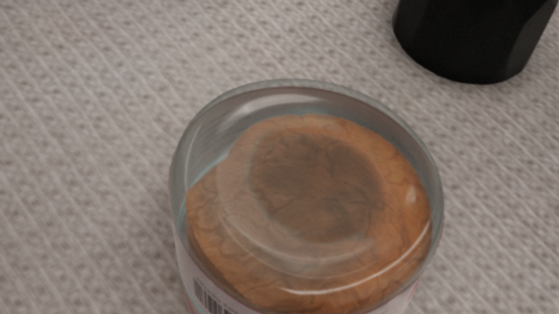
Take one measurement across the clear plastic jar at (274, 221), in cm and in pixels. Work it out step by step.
Actual size ≈ 7.7 cm
Edges: (172, 221), (443, 221)
Size in the image = 443 − 172 = 271 px
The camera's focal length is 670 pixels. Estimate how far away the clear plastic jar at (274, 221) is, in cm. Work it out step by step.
Depth = focal length × actual size / size in the image = 670 × 7.7 / 271 = 19.0 cm
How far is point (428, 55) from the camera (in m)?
0.319
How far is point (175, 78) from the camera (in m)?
0.301
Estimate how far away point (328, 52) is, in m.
0.323
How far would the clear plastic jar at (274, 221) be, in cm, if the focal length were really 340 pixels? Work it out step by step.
Depth = focal length × actual size / size in the image = 340 × 7.7 / 271 = 9.7 cm
